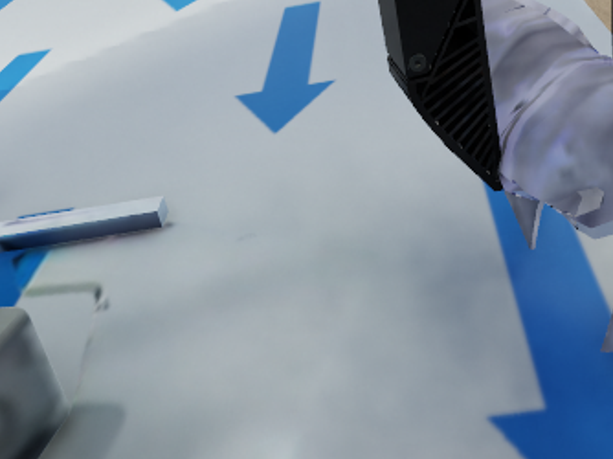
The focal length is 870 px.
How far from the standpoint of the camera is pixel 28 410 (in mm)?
289

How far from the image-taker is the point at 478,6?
240mm

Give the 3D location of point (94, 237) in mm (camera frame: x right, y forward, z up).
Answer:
(-102, 430, -4)

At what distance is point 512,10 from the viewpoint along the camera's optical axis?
30.8cm

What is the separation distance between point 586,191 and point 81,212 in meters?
0.277

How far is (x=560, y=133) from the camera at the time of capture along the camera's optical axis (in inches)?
9.35

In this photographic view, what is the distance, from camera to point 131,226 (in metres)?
0.426

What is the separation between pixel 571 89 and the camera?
0.808 ft

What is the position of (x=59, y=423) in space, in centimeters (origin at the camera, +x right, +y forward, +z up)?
(-8.4, 30.4, -6.6)

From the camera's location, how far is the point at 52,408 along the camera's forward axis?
300 millimetres

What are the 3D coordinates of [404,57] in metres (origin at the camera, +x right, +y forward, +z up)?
(0.028, 0.244, 0.048)

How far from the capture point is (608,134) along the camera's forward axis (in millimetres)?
229

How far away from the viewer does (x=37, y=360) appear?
11.59 inches

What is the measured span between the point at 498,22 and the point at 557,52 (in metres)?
0.037
